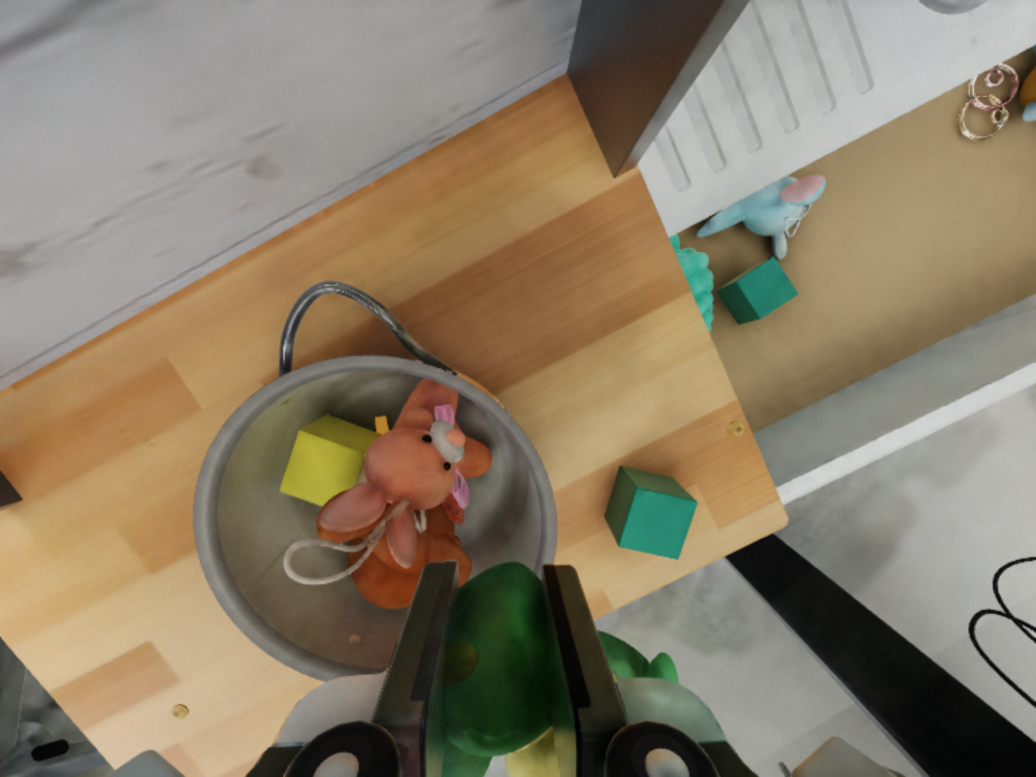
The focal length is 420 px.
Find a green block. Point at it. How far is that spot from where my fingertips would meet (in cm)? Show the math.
Where the fingertips would meet: pixel (501, 608), depth ≈ 9.0 cm
Green block: pixel (757, 301), depth ≈ 27.1 cm
Forward = object depth − fingertip depth = 27.1 − 9.0 = 18.1 cm
Right of the fingertips ≈ 15.7 cm
Down from the fingertips ≈ -10.3 cm
Total distance = √(forward² + right² + down²) = √(18.1² + 15.7² + (-10.3)²) = 26.1 cm
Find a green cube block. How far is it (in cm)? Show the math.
Location: (644, 502)
Edge pixels: (608, 501), (690, 525)
Size in pixels = √((690 − 608)² + (525 − 501)²) = 85 px
Physical size ≈ 4.0 cm
Distance from the camera = focal length × physical size / size in pixels = 420 × 4.0 / 85 = 19.8 cm
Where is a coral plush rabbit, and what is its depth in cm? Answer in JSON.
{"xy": [391, 463], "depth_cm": 14.9}
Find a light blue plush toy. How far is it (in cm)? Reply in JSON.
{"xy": [779, 217], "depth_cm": 27.3}
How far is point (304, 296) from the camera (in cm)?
14.0
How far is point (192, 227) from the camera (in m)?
0.154
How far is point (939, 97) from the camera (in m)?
0.285
